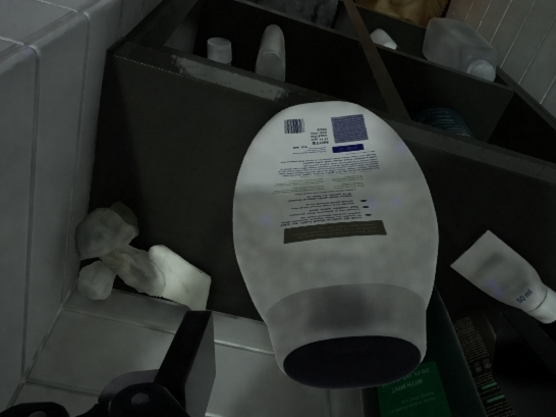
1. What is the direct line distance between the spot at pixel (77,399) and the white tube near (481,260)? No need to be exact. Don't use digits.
thirty-three centimetres
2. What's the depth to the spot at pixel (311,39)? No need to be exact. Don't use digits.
sixty-four centimetres
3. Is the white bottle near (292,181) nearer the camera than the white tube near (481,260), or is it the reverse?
the white bottle
